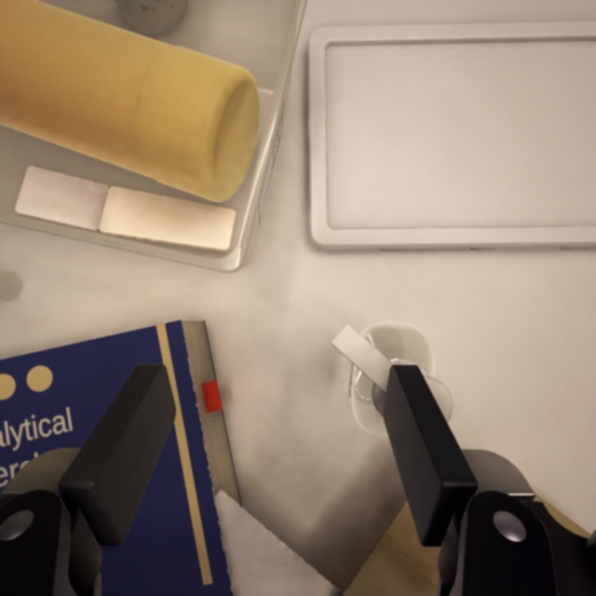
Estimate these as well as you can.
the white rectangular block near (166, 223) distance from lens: 10.9 inches.
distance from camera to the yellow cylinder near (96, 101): 8.1 inches.
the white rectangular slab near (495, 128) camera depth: 11.0 inches.
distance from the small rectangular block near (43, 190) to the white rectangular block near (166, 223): 4.5 inches.
